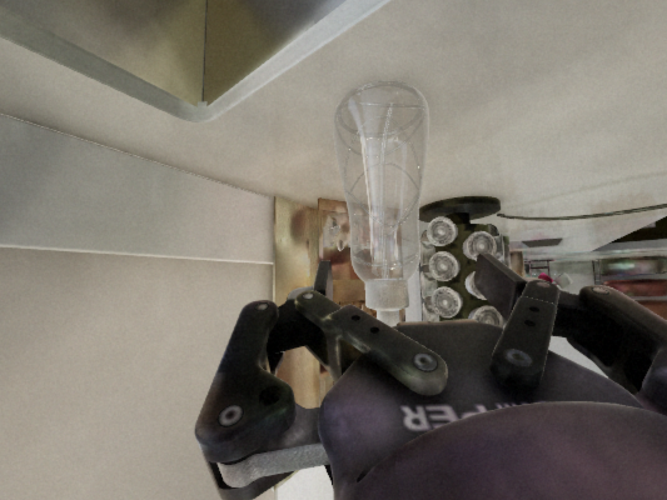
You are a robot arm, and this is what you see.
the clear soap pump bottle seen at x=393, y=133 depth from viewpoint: 171 mm
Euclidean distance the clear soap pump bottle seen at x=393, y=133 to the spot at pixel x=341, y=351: 141 mm
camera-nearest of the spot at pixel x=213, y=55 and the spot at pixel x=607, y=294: The spot at pixel x=607, y=294
